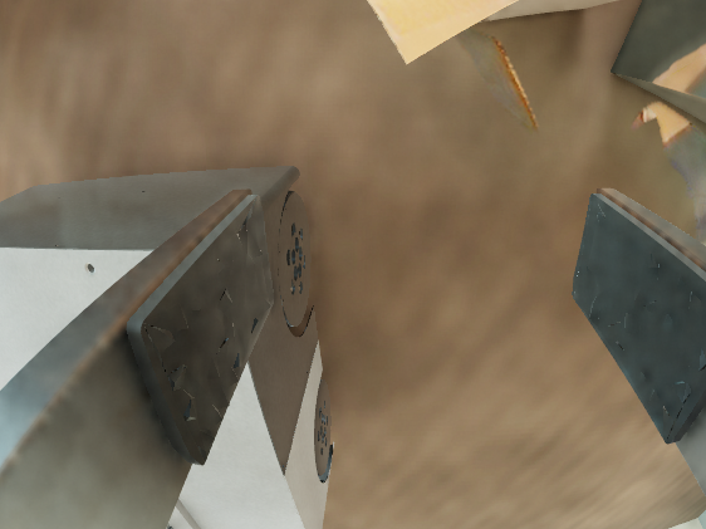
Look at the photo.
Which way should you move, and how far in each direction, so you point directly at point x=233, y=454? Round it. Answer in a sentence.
The sideways and vertical offset from the gripper's axis to point x=233, y=454 is 18 centimeters to the left and 34 centimeters down.
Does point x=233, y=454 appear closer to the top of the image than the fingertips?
No.
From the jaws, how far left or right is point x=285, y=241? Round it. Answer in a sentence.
Centering the tool tip on point x=285, y=241 calls for a sideways translation of 13 centimeters to the left.
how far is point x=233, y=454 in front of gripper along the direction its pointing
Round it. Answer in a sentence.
The approach depth from the fingertips to point x=233, y=454 is about 18 centimeters.
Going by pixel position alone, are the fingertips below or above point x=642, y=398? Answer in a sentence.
The fingertips appear above point x=642, y=398 in the frame.
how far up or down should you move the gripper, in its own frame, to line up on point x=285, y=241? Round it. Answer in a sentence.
The up/down offset of point x=285, y=241 from the tool axis, in gripper coordinates, is 16 centimeters down.
